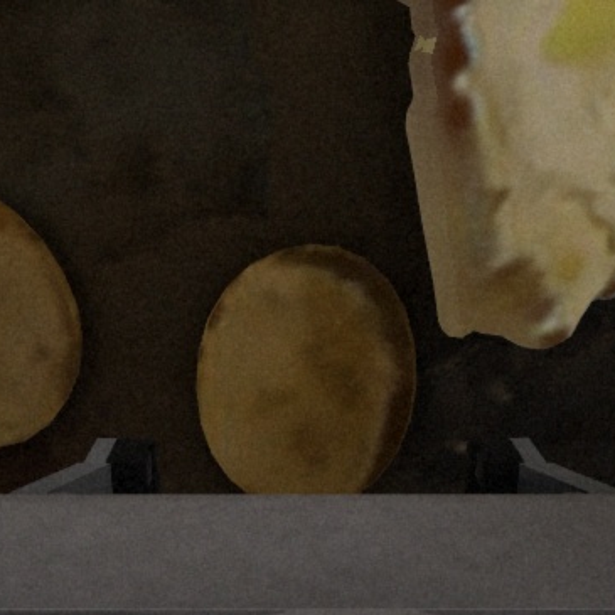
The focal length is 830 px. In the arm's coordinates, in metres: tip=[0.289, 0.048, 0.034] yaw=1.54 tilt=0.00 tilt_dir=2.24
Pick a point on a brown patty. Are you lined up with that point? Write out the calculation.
Brown patty: pixel (275, 415)
Spot straight below the gripper: (307, 384)
Offset right in the picture ≈ -0.010 m
Offset up in the picture ≈ -0.010 m
Picture right, in the arm's axes = (cos(yaw), sin(yaw)) = (cos(1.54), sin(1.54)) = (0.031, 1.000)
Picture up, in the arm's axes = (-sin(yaw), cos(yaw)) = (-1.000, 0.031)
Move = offset right × picture right + offset up × picture up = -0.010 × (0.031, 1.000) + (-0.010) × (-1.000, 0.031) = (0.010, -0.010) m
Goal = tip + move = (0.289, 0.048) + (0.010, -0.010) = (0.299, 0.038) m
Distance to move = √(0.010² + (-0.010)²) = 0.014 m
Lined up (within 0.02 m)? 0.014 < 0.02, so yes
